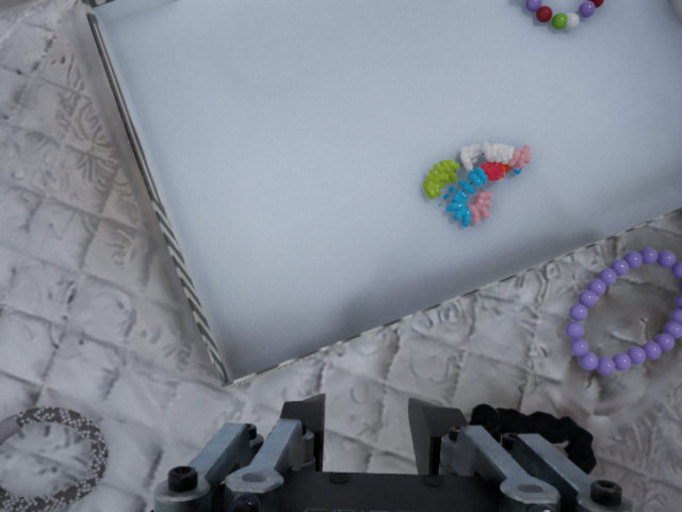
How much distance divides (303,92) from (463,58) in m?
0.098

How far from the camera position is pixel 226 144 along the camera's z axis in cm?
36.8

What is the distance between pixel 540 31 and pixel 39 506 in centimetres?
38.4

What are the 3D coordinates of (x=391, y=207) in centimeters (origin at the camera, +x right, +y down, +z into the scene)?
(2.9, -2.7, 36.3)

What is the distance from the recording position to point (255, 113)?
14.66 inches

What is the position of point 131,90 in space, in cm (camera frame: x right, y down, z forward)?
(-12.2, -9.7, 37.3)

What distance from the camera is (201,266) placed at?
35.3 centimetres

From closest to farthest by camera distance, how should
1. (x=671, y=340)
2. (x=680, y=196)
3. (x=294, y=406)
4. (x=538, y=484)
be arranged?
(x=538, y=484), (x=294, y=406), (x=671, y=340), (x=680, y=196)

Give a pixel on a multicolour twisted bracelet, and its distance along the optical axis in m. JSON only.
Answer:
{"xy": [501, 161], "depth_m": 0.358}

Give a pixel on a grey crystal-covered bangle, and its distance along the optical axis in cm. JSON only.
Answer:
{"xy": [6, 428], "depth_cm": 32.9}

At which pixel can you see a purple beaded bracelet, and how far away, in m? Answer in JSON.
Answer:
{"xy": [580, 348], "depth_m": 0.343}

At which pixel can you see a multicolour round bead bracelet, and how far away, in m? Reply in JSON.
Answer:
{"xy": [590, 8], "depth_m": 0.382}

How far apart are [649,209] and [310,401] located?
26.0cm

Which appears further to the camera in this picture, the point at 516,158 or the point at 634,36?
the point at 634,36

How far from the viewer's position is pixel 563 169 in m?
0.370

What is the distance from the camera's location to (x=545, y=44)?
0.387 meters

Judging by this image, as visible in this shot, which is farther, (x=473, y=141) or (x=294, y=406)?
(x=473, y=141)

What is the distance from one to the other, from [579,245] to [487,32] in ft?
0.458

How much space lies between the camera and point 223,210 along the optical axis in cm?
36.0

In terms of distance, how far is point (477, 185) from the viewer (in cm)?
35.3

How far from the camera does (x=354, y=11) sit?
388 millimetres
